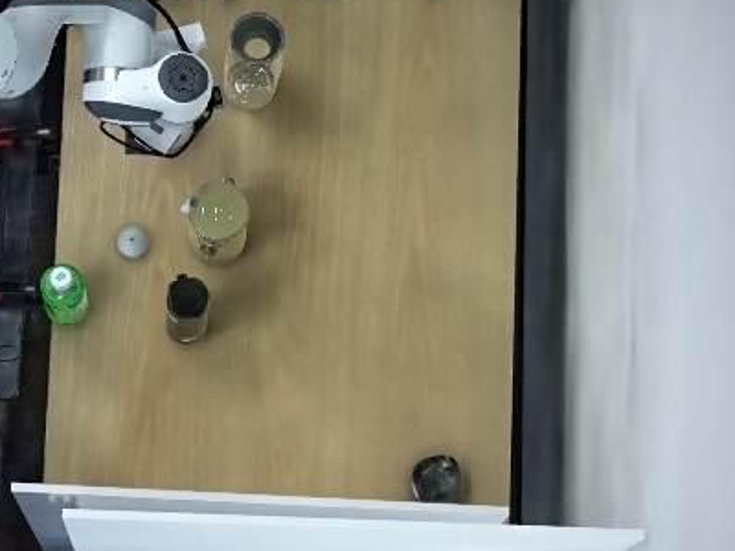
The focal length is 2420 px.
* **camera depth of the clear glass carafe seen at (252, 78):** 12.2 feet
* **camera-to-black thermos bottle seen at (173, 327) distance:** 12.1 feet
* **distance from camera to point (688, 494):** 9.6 feet
* **measured distance the olive green canister seen at (221, 206) to point (388, 65):** 1.4 feet
* **the olive green canister seen at (221, 206) distance to camera:** 12.1 feet
* **camera range to point (430, 280):** 12.6 feet
